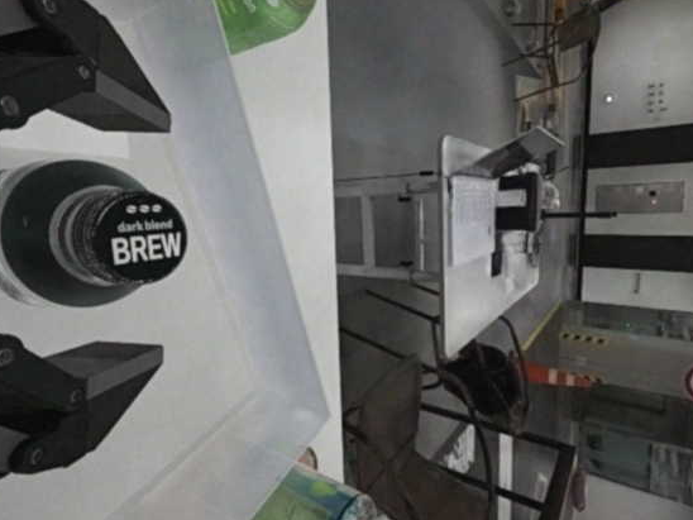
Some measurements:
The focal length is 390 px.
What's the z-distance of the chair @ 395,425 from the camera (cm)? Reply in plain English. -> Somewhere near 140.1 centimeters.
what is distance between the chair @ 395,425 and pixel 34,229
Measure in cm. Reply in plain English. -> Somewhere around 141.5 centimeters.
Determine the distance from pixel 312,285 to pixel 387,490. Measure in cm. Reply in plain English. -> approx 123.6 centimeters
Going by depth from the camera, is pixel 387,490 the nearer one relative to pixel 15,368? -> No.
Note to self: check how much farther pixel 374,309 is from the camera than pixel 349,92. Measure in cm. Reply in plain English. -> By about 26.1 centimeters.
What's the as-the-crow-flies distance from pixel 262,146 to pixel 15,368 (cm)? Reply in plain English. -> It's about 31.5 centimeters.
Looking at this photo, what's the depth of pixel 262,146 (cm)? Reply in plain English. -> Close to 37.7 centimeters.
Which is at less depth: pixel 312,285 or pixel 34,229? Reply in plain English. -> Pixel 34,229 is closer.
